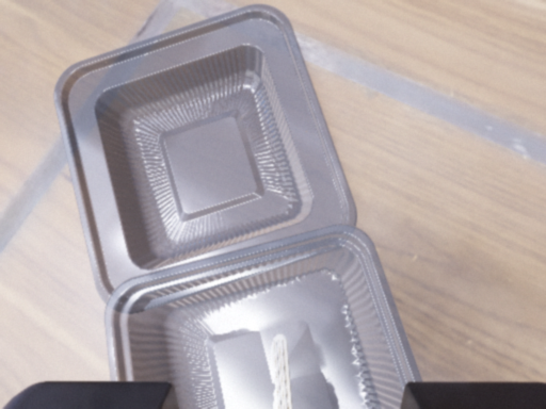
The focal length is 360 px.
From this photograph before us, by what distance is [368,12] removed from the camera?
255 millimetres

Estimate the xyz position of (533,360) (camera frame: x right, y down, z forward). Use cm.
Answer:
(14.1, 8.4, 19.4)

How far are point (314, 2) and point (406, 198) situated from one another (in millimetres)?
158

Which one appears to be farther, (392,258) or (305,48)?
(305,48)

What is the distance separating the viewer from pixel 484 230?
212mm

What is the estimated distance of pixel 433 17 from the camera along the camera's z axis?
0.816 feet

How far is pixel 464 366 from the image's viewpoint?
197mm

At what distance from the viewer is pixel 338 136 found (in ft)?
0.773

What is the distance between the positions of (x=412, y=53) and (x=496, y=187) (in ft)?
0.342

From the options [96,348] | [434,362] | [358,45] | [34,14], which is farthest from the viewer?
[34,14]

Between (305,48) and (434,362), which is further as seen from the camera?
(305,48)

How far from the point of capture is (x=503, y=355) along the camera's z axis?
0.196 metres

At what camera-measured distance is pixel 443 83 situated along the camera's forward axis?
23.7 cm

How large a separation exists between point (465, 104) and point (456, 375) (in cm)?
16.3

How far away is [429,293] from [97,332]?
201mm

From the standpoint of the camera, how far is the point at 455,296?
0.206 metres

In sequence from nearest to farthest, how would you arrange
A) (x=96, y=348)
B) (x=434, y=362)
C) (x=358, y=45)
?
1. (x=434, y=362)
2. (x=96, y=348)
3. (x=358, y=45)

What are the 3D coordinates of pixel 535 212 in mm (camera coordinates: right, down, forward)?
(155, 5, 212)

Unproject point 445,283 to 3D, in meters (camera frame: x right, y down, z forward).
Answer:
(0.099, 0.046, 0.208)

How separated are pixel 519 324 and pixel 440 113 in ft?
0.434

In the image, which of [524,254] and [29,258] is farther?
[29,258]

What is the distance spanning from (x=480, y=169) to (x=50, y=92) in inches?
11.91

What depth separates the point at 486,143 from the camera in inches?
8.84
